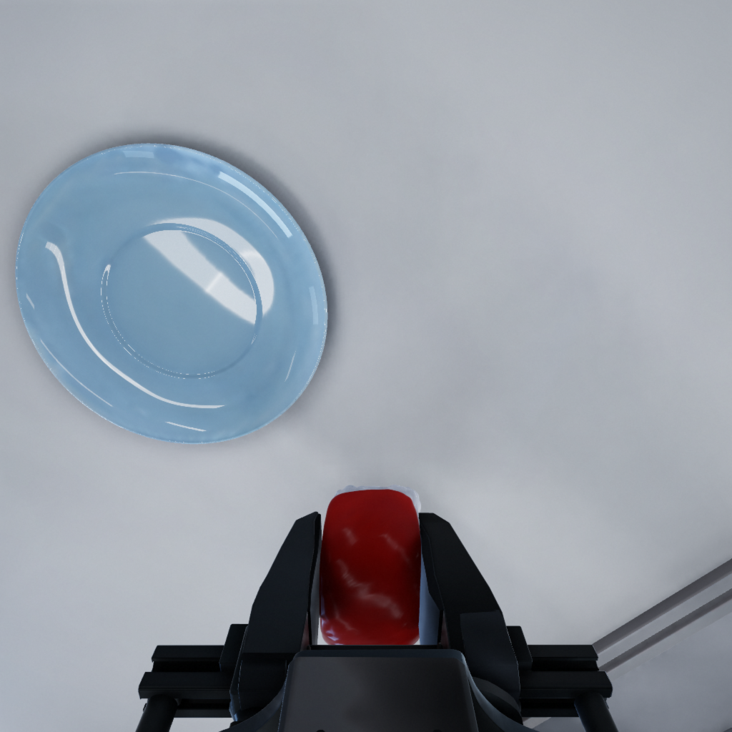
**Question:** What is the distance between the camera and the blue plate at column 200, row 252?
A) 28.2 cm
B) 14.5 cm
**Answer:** B)

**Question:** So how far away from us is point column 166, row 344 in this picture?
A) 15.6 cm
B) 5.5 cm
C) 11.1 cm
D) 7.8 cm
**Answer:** A)

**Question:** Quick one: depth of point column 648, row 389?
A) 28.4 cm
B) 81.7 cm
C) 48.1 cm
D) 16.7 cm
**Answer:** D)

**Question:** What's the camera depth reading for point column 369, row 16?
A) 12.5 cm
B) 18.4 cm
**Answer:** A)

